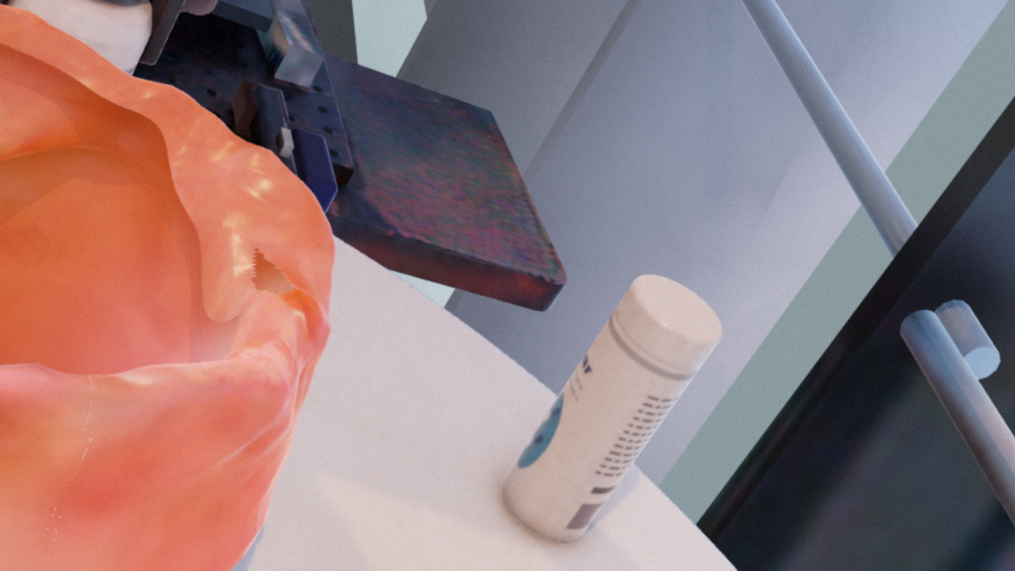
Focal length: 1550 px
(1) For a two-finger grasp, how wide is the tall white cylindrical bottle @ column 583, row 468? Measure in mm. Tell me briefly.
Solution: For the tall white cylindrical bottle @ column 583, row 468, the width is 41 millimetres.
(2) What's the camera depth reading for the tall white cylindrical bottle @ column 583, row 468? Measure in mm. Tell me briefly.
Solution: The depth of the tall white cylindrical bottle @ column 583, row 468 is 635 millimetres.
